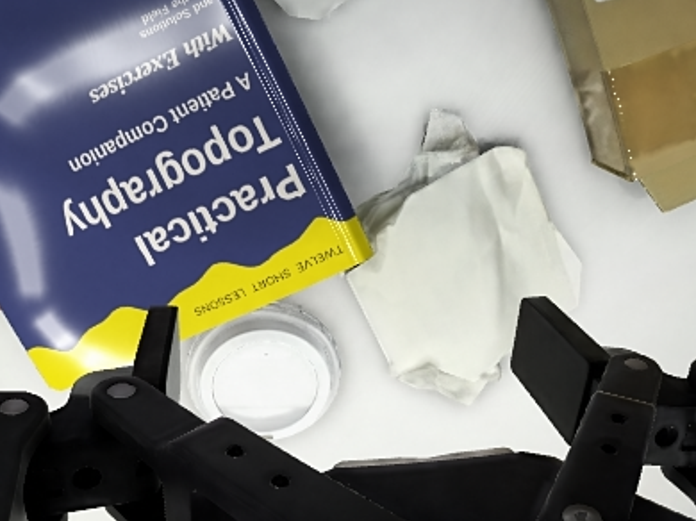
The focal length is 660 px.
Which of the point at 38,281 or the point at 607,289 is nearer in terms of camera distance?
the point at 38,281

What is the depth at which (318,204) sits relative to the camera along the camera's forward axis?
310 mm

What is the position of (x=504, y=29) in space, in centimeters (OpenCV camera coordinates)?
(8.8, -12.3, 33.9)

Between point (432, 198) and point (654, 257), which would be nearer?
point (432, 198)

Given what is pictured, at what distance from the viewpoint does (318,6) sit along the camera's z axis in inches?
12.56

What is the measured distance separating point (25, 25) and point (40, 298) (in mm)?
135

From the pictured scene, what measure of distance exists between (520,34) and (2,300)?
310 millimetres

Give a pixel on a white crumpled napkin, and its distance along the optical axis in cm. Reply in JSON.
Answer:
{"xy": [461, 231], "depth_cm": 35.9}

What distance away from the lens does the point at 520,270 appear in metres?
0.381

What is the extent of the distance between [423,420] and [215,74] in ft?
0.825

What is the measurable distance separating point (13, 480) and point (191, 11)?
24.0cm

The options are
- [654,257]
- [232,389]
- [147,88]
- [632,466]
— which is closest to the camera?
[632,466]

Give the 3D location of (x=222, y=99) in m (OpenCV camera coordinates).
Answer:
(-0.056, -0.073, 0.288)

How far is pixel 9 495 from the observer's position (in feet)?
0.259

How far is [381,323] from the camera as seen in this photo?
0.382 meters

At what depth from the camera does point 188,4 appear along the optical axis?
0.891ft

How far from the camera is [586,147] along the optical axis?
0.368m

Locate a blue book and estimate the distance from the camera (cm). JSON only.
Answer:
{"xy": [138, 175], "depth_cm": 29.5}

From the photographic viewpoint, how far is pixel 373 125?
347mm
